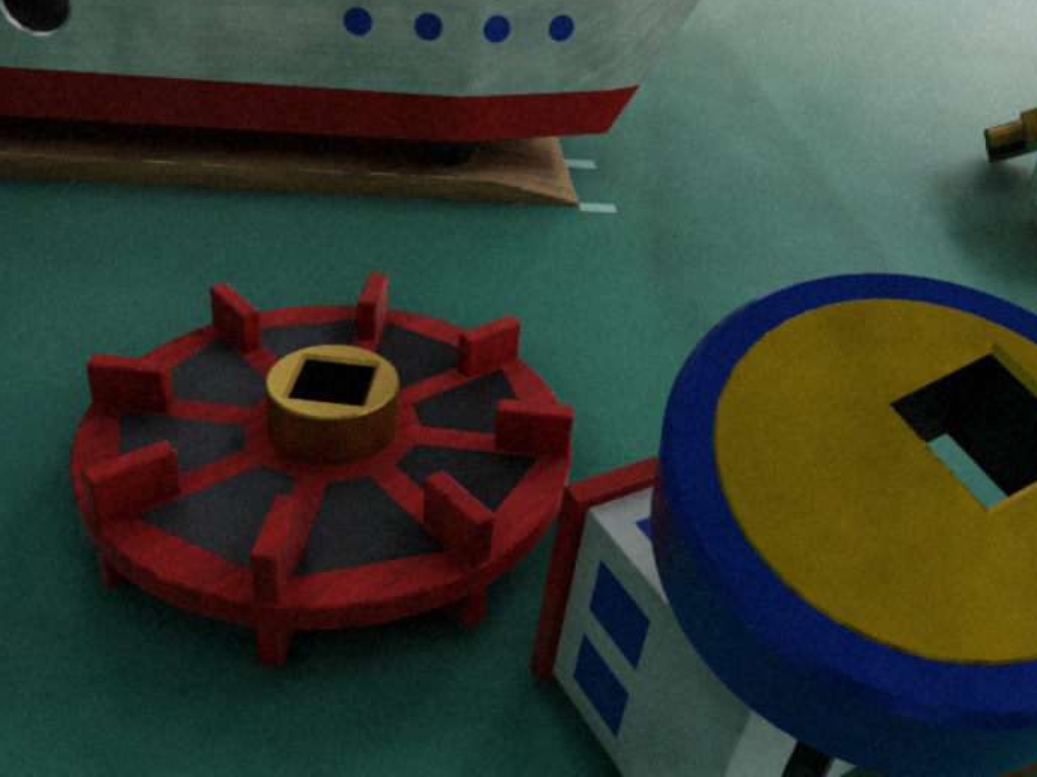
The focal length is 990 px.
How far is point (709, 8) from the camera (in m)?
0.440
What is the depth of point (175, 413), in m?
0.139
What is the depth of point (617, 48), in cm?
23.4
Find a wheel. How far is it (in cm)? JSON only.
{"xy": [407, 455], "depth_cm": 13.7}
